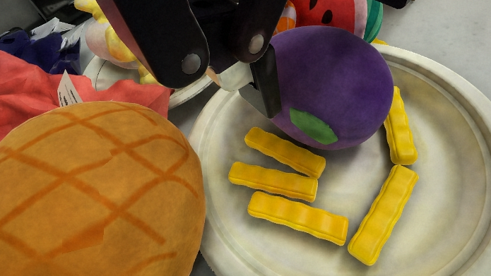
Query: Along whichever side is longest, how long is the toy fry @ (x=263, y=208)? Measure in inches.
Result: about 2.0 inches
Query: The toy fry @ (x=263, y=208) width? Measure in inches.
Result: about 0.5 inches
Query: Depth reading at the purple round plushie @ (x=334, y=87)? Measure in inches.
Result: about 4.4 inches
